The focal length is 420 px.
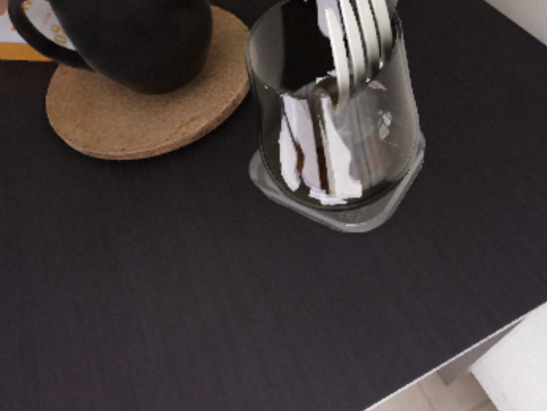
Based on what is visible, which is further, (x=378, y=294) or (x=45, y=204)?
(x=45, y=204)

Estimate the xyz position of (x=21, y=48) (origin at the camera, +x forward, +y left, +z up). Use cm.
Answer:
(39.0, 22.7, 14.2)

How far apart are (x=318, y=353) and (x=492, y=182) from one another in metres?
0.153

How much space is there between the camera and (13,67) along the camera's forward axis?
0.416m

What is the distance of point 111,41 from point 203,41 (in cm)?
6.5

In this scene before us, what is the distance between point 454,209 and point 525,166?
0.188 ft

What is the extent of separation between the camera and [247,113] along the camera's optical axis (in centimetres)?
33.2

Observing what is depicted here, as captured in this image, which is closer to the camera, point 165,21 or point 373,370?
point 373,370

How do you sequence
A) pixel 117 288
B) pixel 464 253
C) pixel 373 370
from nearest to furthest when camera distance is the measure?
1. pixel 373 370
2. pixel 464 253
3. pixel 117 288

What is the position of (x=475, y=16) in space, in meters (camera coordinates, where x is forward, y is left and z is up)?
(0.339, -0.170, 0.160)

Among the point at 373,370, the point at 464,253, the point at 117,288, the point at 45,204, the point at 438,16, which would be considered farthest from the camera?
the point at 438,16

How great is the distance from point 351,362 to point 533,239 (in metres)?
0.128

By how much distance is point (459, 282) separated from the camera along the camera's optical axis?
0.780 feet

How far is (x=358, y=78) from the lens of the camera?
0.119 metres

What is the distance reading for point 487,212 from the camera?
0.254 meters

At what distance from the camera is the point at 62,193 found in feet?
1.066

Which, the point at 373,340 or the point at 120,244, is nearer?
the point at 373,340

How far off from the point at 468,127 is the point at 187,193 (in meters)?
0.204

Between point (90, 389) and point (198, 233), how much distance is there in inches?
4.15

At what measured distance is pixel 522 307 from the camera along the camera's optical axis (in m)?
0.225

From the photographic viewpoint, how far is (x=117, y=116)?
1.120ft

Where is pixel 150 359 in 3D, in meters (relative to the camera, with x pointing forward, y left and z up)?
(0.251, 0.069, -0.087)

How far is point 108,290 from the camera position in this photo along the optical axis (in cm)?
27.8
